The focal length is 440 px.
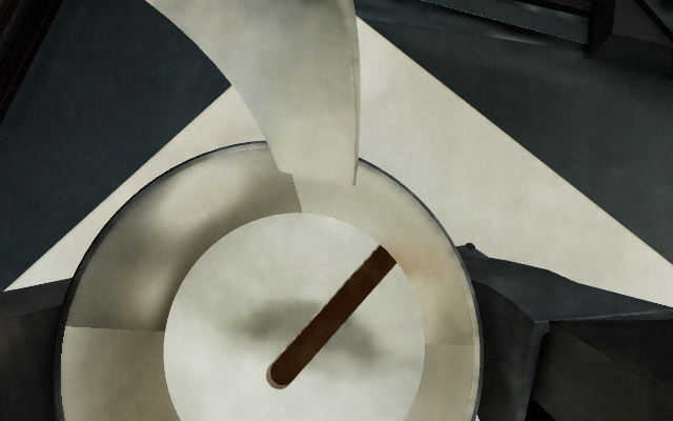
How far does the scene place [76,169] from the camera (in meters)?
0.25

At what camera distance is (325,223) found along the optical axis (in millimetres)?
132

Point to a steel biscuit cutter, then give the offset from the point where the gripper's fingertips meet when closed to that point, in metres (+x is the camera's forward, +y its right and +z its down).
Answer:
(247, 40), offset (-0.048, 0.002, -0.024)

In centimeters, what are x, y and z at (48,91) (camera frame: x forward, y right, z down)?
(26.5, -17.3, -7.2)

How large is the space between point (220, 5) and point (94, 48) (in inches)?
11.94

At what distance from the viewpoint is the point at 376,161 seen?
13.8 centimetres

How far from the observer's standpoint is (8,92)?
0.850 ft

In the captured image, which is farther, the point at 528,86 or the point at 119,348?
the point at 528,86

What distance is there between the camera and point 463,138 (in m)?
0.14

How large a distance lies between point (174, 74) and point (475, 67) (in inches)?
7.30

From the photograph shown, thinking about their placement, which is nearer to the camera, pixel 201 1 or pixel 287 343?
pixel 201 1

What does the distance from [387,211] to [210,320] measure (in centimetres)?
7.9

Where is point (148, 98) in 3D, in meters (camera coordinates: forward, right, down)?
(0.264, -0.113, -0.067)

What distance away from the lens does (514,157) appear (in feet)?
0.45

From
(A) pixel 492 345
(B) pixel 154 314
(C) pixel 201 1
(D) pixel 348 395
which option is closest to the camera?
(C) pixel 201 1

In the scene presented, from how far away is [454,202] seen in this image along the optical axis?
0.440 feet

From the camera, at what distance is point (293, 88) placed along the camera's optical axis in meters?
0.04

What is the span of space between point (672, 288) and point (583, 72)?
188 millimetres
